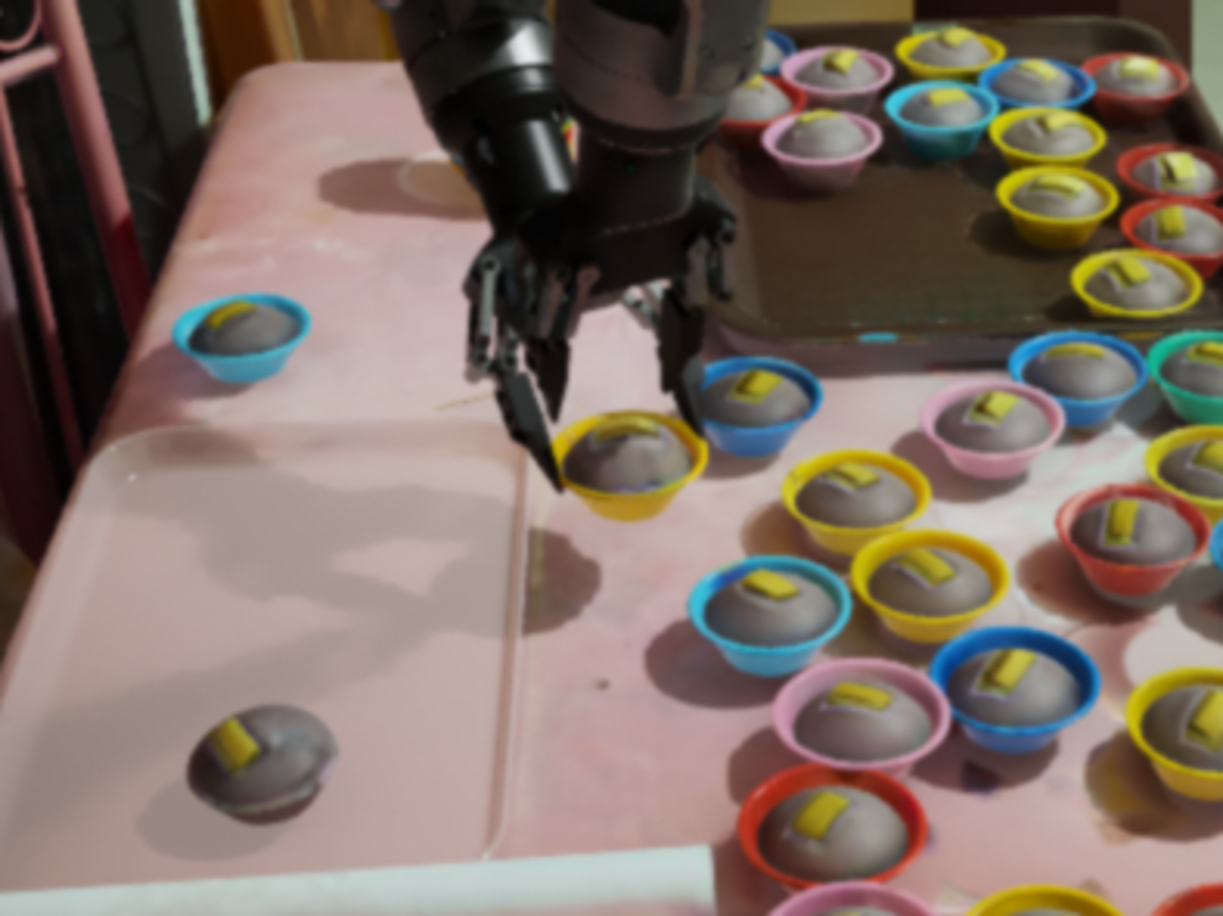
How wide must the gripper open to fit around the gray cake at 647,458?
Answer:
roughly 0.038 metres
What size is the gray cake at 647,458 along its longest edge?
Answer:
roughly 0.061 metres
